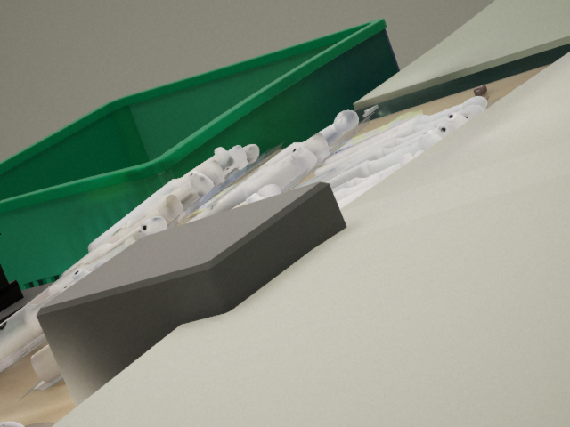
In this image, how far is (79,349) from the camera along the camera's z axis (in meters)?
1.678

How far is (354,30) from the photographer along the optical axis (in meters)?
3.379

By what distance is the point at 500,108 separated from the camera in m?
2.023

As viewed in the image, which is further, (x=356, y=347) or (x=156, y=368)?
(x=156, y=368)

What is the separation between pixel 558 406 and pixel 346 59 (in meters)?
2.182

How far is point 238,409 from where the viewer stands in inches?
51.57

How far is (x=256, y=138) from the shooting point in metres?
2.966

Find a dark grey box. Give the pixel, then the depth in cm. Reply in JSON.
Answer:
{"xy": [281, 232], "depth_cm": 167.0}

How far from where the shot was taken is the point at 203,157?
2.844 meters

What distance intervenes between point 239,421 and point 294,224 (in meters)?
0.419

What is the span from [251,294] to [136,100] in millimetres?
1982

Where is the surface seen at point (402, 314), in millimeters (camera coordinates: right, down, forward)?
(70, 61, 1377)

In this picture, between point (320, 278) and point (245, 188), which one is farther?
point (245, 188)

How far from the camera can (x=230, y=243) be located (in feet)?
5.355

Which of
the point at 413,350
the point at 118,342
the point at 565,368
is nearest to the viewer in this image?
the point at 565,368

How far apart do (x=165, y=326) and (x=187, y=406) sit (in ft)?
0.869

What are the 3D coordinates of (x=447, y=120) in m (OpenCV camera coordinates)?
(0.160, -0.092, 2.254)

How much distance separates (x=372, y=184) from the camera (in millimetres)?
2027
